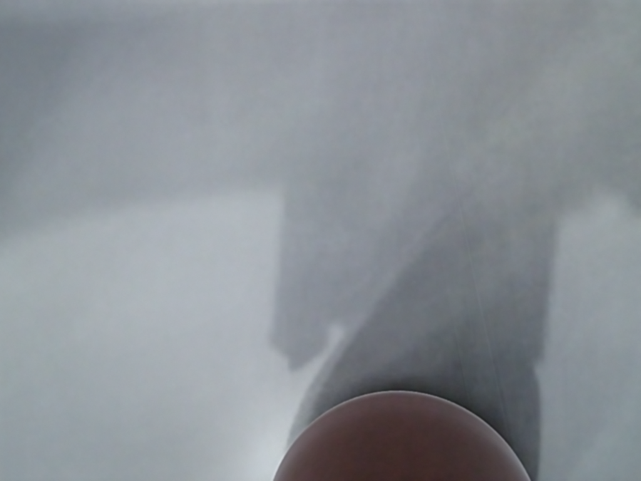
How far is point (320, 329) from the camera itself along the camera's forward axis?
0.235 m

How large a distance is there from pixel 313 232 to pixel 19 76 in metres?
0.130

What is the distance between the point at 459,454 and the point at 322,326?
0.258ft

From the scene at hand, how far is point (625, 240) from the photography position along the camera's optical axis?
0.734 ft

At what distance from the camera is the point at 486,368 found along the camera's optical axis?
0.754 feet

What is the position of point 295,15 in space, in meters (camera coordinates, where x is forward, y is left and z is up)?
(0.231, 0.009, 0.084)

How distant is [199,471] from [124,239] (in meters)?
0.095

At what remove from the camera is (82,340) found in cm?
24.3

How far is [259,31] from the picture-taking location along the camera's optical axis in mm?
232

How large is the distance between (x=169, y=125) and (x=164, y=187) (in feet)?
0.078

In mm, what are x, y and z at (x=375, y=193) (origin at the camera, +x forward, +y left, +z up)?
(231, -20, 17)

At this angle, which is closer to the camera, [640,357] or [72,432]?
[640,357]

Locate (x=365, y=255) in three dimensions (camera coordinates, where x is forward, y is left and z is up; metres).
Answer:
(0.232, -0.017, -0.006)

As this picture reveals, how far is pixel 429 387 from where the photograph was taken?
0.232 m

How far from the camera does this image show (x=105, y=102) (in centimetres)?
23.9

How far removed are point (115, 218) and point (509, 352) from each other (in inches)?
6.21

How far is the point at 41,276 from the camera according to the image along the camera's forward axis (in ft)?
0.800

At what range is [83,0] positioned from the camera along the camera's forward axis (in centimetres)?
23.8

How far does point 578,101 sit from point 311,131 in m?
0.097
